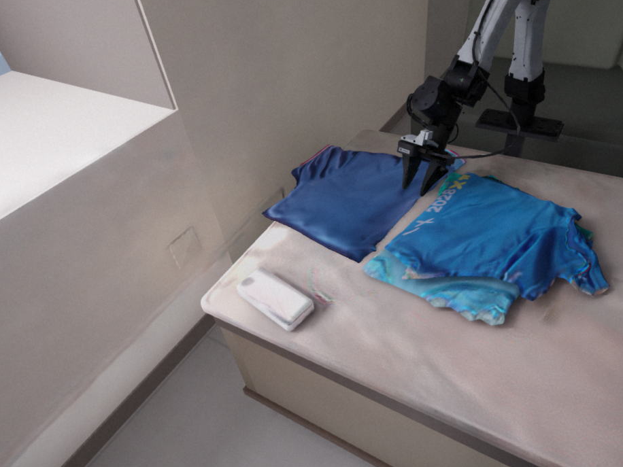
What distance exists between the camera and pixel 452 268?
0.776 meters

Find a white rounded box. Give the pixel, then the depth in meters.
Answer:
[289,306], 0.777 meters

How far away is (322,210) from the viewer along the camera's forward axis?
98.5cm

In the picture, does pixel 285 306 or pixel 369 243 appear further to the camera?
pixel 369 243

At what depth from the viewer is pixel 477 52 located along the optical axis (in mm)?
865

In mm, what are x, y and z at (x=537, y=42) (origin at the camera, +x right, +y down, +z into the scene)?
(510, -431, 960)

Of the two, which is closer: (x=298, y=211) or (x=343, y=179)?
(x=298, y=211)

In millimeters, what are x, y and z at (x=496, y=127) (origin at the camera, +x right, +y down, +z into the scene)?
(497, -285, 1151)

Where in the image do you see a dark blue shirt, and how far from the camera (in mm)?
(375, 200), 993 mm

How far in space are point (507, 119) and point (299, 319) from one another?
2.639ft

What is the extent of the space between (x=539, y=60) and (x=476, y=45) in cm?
23.8

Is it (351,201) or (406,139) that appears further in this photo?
(351,201)

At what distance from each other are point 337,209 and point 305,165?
208mm

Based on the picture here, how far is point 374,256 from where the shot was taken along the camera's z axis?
33.95 inches

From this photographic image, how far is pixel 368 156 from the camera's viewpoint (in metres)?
1.127

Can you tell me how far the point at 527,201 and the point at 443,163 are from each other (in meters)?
0.188

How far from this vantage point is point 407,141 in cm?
87.7

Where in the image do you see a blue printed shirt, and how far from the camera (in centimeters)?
(486, 242), 81.3 centimeters

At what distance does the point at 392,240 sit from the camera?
0.865 meters

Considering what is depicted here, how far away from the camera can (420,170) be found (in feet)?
3.454
